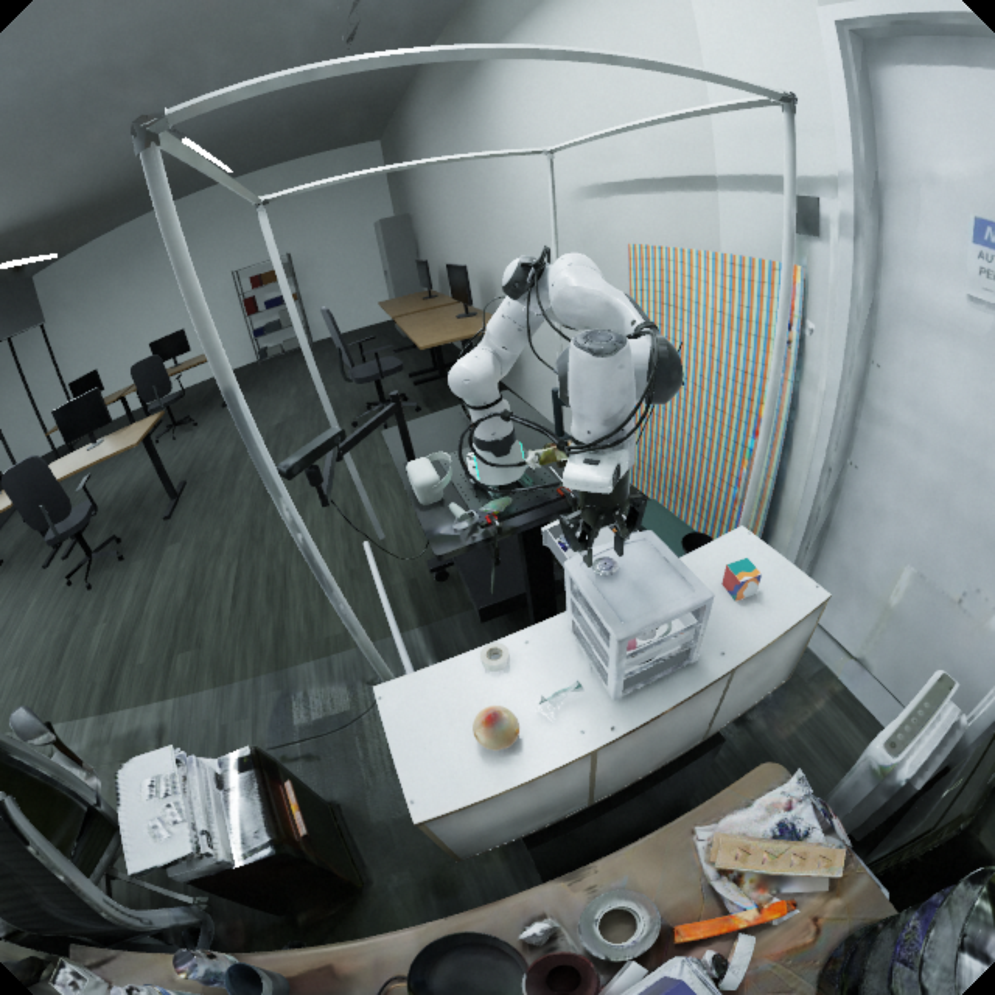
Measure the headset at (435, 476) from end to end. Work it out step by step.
Physical size ≈ 12.7 cm
Opposite edges: (412, 485), (452, 471)
Size in pixels = √((452 − 412)² + (485 − 471)²) = 42 px
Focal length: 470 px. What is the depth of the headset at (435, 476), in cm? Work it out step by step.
Distance from the camera = focal length × physical size / size in pixels = 470 × 12.7 / 42 = 142.1 cm
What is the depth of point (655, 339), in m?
0.565
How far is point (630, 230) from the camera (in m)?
1.815
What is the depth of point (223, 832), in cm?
81.4
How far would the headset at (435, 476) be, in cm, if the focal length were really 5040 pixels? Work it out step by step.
Distance from the camera = focal length × physical size / size in pixels = 5040 × 12.7 / 42 = 1524.0 cm
